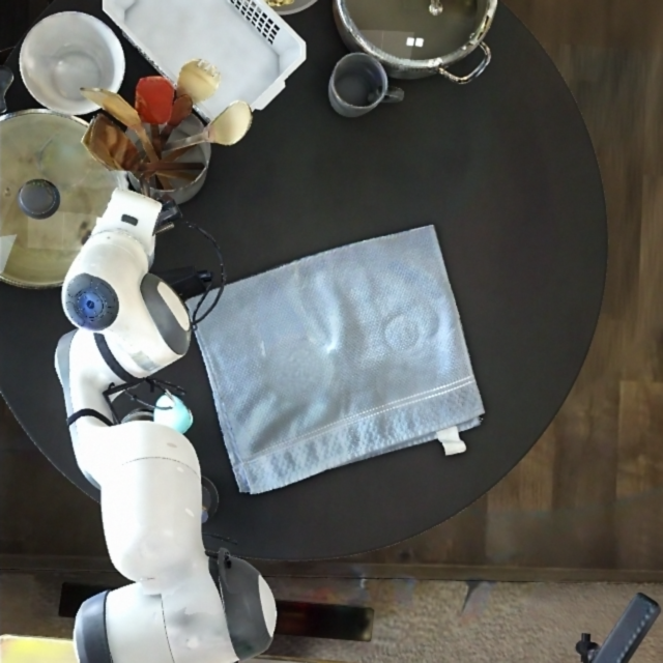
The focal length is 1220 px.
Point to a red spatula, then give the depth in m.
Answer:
(150,106), 1.784 m

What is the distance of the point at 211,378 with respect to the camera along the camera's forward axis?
1.957 m

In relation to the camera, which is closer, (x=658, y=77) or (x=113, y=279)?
(x=113, y=279)

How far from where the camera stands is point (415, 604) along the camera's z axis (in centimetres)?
275.0

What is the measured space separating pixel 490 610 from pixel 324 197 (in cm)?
120.9

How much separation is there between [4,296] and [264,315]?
0.410 m

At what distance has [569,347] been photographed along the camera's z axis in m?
2.041

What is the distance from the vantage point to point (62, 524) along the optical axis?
2662 mm

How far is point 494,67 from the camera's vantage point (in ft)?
6.703

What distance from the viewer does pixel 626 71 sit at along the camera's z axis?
287.6 cm

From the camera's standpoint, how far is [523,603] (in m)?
2.783

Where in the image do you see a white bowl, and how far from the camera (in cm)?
(68, 65), 194.1 cm

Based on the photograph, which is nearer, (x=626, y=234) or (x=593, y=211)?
(x=593, y=211)

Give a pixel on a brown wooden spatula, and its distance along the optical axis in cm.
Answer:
(127, 160), 175.8 cm

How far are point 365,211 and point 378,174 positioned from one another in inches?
2.59

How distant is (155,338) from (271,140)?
0.592 metres

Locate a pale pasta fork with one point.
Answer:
(202, 79)

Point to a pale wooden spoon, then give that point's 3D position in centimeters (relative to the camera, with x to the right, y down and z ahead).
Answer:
[236,126], at (-13.6, -29.4, 175.7)

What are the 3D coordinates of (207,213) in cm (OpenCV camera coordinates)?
(-19.9, -18.9, 197.1)

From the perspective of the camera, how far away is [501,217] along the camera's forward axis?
80.11 inches

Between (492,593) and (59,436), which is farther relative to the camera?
(492,593)

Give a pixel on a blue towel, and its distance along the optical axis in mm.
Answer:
[318,325], 1977 mm

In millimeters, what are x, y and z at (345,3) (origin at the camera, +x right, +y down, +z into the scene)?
(22, -507, 1894)
